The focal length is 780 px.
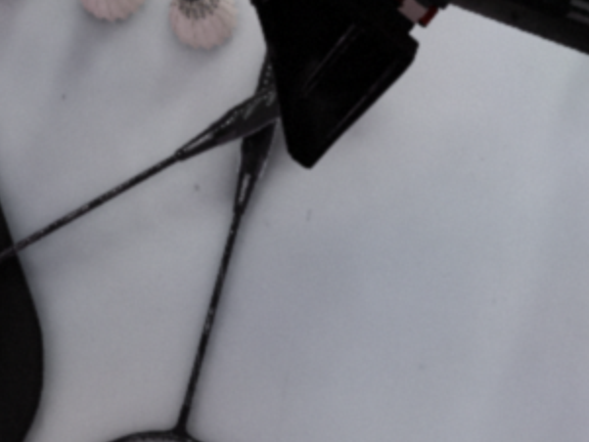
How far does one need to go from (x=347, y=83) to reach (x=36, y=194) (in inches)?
19.04

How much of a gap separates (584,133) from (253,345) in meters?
0.372

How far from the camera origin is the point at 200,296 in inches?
28.43

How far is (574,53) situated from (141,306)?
0.473m

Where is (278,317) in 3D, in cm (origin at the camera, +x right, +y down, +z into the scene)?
(-1.3, 9.0, 71.9)

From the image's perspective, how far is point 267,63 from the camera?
72.1 cm

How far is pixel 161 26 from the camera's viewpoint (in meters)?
0.753

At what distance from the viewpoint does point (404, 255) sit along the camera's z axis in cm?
72.4

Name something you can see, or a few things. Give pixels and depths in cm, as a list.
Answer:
- black badminton racket (235, 126): 68.9 cm
- white shuttlecock (96, 0): 73.3 cm

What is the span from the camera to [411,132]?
73.8 centimetres

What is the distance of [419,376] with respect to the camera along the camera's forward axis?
0.710m

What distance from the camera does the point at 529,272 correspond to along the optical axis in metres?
0.720

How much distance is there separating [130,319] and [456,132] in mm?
350

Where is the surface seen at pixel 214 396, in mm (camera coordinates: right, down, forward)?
(-72, 160, 711)

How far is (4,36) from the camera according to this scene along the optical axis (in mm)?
754
